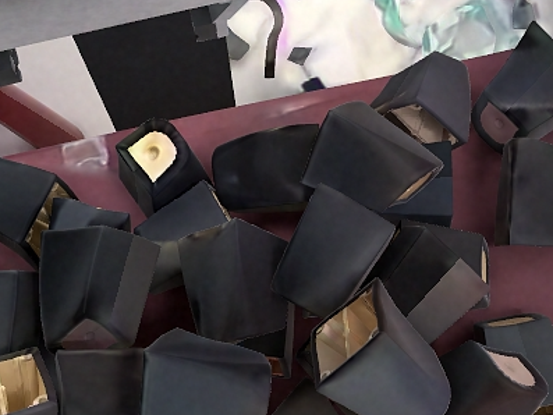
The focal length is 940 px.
Q1. Say whether the spot at pixel [371, 142] is located less than 300 mm from the camera that shot this.
Options: Yes | No
A1. No

Q2. Is the spot at pixel [376, 378] or the spot at pixel [408, 114] the nearer one?
Options: the spot at pixel [376, 378] | the spot at pixel [408, 114]
A2. the spot at pixel [376, 378]

Q3. I want to know how far the spot at pixel [3, 382] is from the camera.
Options: 890 mm | 568 mm
A3. 568 mm

